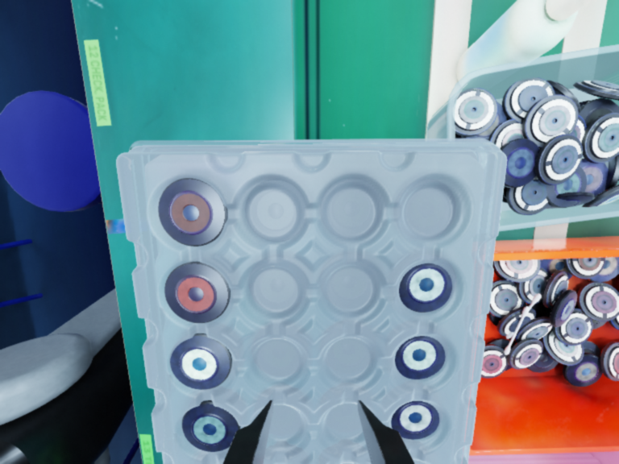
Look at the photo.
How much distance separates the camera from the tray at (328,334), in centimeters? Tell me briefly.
It's 16.3 cm away.
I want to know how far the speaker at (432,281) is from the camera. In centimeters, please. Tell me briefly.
Depth: 16.4 cm.
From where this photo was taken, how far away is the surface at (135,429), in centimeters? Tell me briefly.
It's roughly 121.8 cm from the lens.
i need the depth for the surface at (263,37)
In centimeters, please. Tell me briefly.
Looks like 24.4 cm.
